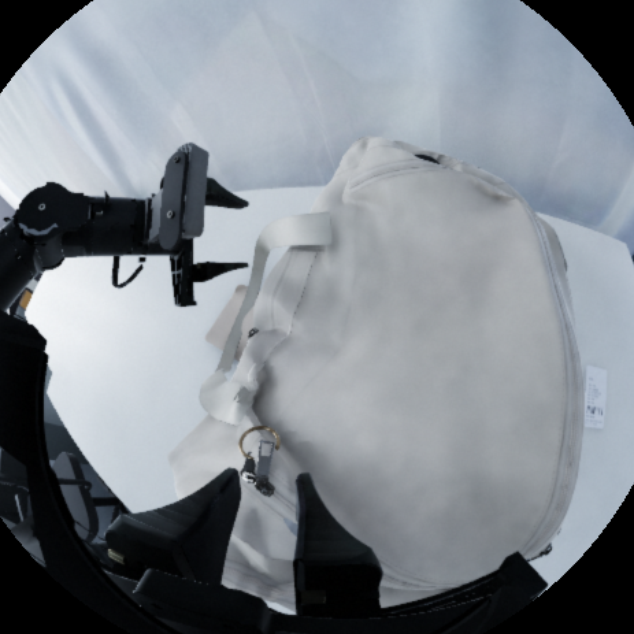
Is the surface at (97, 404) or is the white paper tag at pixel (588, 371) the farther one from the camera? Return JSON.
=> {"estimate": "surface at (97, 404)"}
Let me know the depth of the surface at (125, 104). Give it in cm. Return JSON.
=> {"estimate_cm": 34.8}
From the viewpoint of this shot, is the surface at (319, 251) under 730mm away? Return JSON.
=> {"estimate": true}
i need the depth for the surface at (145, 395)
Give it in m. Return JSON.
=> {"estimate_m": 0.383}
